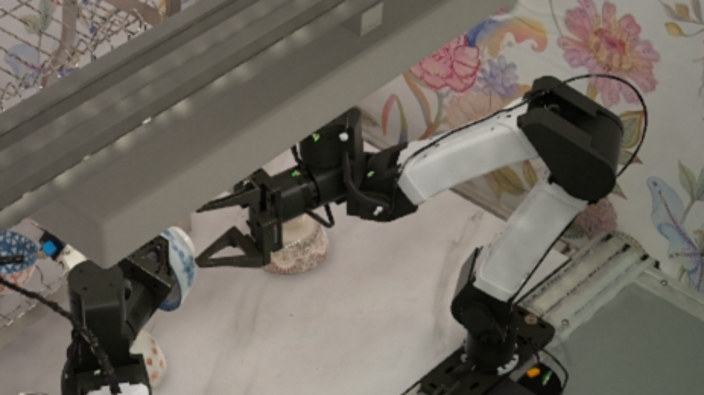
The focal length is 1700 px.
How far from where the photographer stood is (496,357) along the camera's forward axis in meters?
2.13

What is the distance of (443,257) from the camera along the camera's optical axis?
232.7cm

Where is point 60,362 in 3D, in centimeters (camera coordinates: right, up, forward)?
(-37.0, -20.9, 214.1)

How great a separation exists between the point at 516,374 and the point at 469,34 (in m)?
0.50

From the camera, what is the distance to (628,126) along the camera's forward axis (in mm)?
2264

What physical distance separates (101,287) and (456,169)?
1.549 feet

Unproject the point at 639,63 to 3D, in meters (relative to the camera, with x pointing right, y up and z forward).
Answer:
(0.365, 0.171, 2.200)

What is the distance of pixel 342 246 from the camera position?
2335 mm

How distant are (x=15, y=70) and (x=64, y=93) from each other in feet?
5.21

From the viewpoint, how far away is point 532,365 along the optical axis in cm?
218.0

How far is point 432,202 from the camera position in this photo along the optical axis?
2415 millimetres

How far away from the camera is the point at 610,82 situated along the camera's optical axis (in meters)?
2.25

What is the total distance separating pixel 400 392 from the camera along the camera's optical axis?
6.982 feet

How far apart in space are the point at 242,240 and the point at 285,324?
22.2cm

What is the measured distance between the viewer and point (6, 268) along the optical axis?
2.20m

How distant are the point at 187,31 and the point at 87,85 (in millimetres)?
81

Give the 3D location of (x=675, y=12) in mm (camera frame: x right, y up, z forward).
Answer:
(396, 226, 2123)
